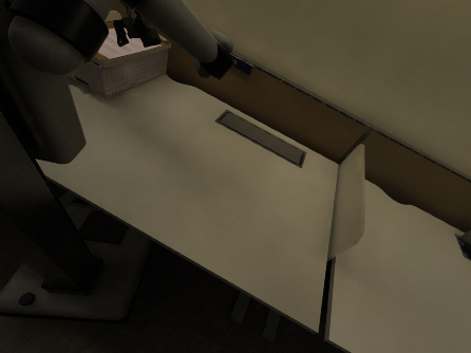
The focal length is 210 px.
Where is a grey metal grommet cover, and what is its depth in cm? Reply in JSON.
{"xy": [239, 126], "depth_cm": 111.0}
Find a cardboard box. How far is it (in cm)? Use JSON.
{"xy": [133, 72], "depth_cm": 97.5}
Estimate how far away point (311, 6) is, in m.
0.878
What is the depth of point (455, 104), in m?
0.895
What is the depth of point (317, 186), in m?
1.009
